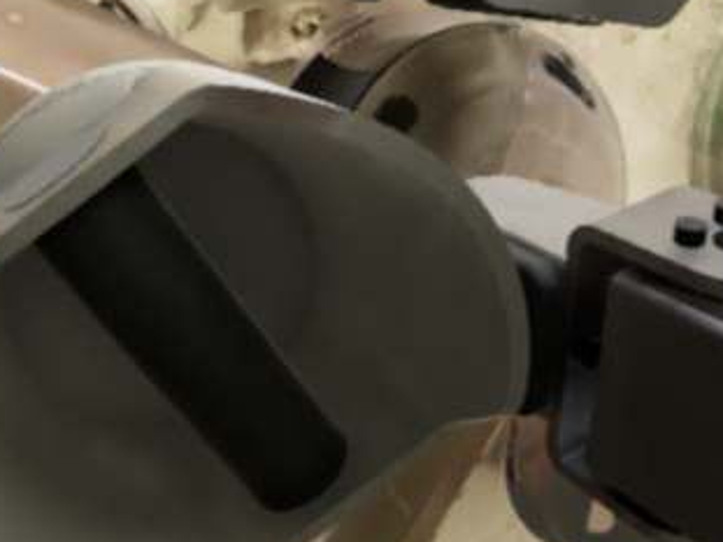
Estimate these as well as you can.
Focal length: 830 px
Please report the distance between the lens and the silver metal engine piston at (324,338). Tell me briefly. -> Depth: 134 mm.
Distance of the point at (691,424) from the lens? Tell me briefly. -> 84 mm or so.
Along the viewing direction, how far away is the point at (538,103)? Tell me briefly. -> Roughly 1167 mm from the viewpoint.
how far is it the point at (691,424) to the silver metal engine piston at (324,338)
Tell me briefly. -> Straight line: 65 mm.
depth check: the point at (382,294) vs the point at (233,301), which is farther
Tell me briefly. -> The more distant is the point at (382,294).
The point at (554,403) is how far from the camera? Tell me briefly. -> Close to 105 mm.
